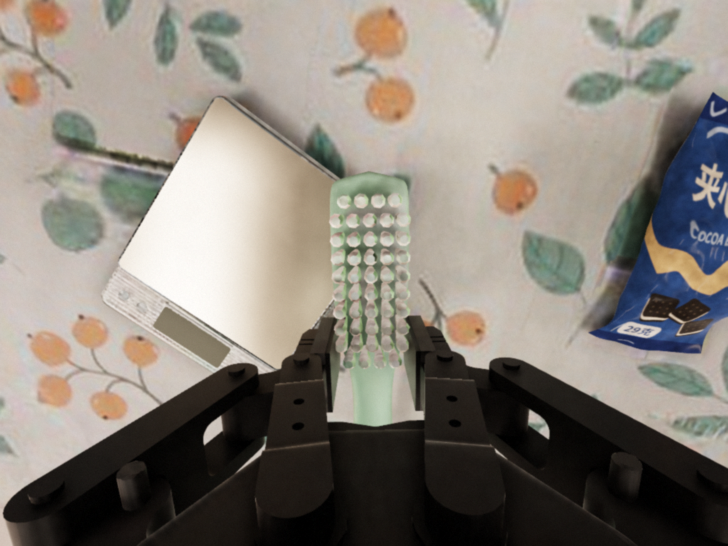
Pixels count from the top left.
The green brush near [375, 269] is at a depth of 0.150 meters.
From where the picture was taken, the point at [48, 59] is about 0.185 meters away.
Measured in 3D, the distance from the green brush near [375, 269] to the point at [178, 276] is 0.106 meters.
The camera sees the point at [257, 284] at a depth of 0.190 meters.
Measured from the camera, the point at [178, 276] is 0.190 meters away.
